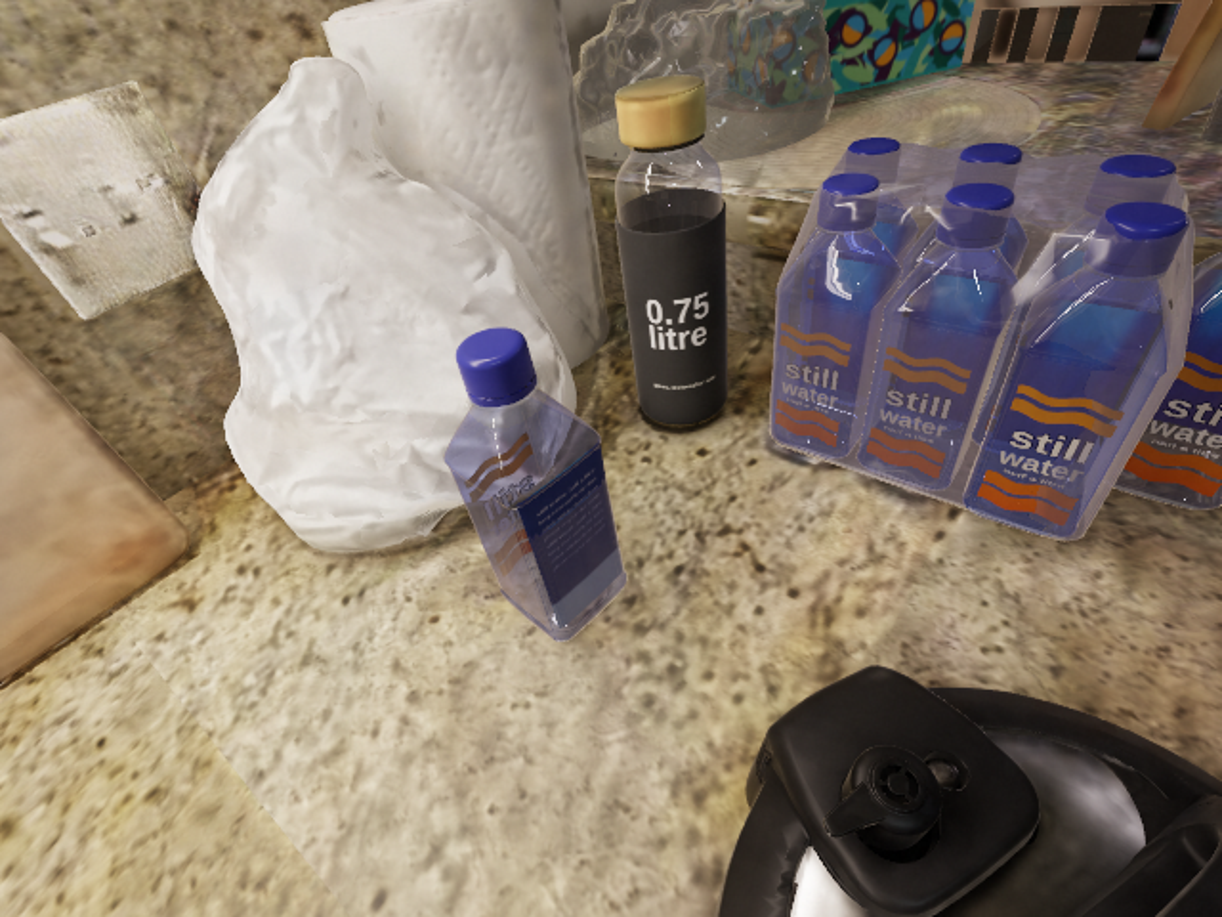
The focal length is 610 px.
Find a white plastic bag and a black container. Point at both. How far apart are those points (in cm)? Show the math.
White plastic bag: pixel (342, 362), depth: about 37.1 cm
Black container: pixel (665, 249), depth: about 38.4 cm
Gap across the image: about 21.0 cm
Depth gap = 38.4 - 37.1 = 1.3 cm
Distance = sqrt(gap across the image^2 + depth gap^2) = sqrt(21.0^2 + 1.3^2) = 21.0 cm
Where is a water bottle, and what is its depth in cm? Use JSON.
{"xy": [541, 486], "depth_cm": 27.3}
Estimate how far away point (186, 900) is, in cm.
28.1
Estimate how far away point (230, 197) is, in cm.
36.0
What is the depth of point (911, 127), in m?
0.550
